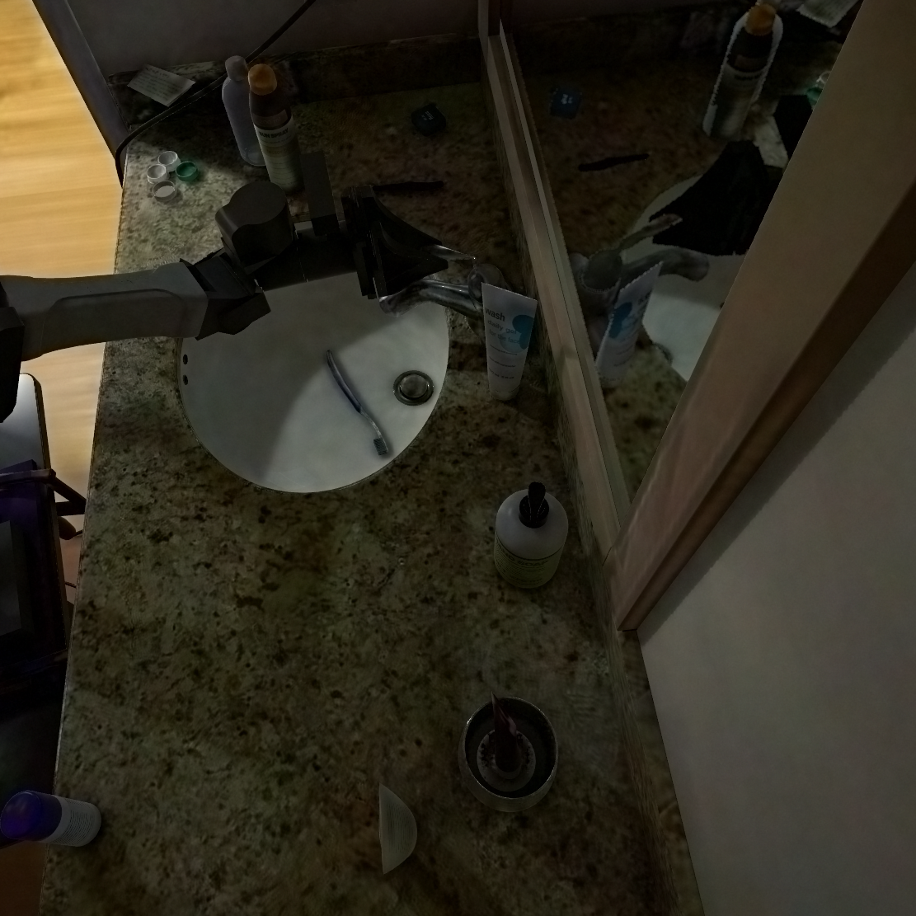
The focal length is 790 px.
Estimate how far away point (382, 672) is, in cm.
79.9
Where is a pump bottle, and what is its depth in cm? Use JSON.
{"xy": [538, 514], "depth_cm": 71.4}
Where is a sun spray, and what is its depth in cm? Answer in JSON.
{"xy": [273, 142], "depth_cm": 105.1}
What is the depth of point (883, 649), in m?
0.320
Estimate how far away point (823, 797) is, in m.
0.389
